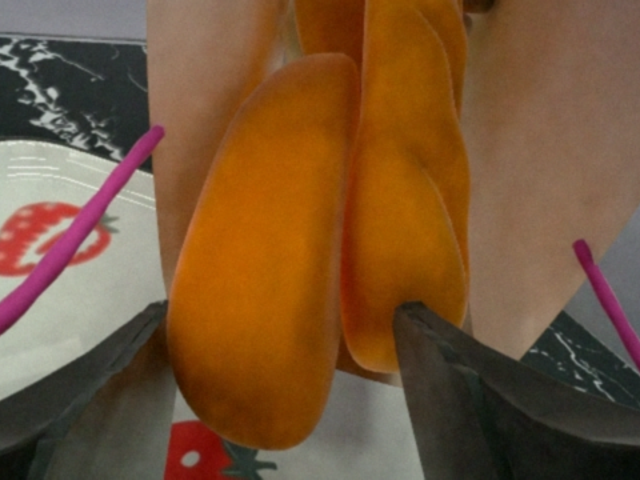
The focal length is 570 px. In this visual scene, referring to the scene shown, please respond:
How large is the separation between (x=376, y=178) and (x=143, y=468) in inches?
3.53

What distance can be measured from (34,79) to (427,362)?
366mm

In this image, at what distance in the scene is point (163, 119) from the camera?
147 mm

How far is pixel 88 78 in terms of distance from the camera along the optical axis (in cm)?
40.8

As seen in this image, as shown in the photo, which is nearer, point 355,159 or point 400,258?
point 400,258

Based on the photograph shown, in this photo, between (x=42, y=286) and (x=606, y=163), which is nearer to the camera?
(x=42, y=286)

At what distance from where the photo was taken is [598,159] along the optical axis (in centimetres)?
16.9

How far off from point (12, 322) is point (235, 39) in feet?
0.387

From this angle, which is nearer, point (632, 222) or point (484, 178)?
point (484, 178)

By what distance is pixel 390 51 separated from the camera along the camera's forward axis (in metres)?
0.187

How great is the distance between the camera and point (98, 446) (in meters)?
0.087

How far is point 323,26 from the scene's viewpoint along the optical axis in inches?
10.81

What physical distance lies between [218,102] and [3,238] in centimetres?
14.4

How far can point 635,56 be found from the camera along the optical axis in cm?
16.1

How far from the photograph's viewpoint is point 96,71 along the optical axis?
42.0 centimetres

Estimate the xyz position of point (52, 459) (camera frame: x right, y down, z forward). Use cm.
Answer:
(-3.4, 2.8, 7.1)

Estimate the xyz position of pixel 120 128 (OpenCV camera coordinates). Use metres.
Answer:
(-0.131, -0.073, 0.369)
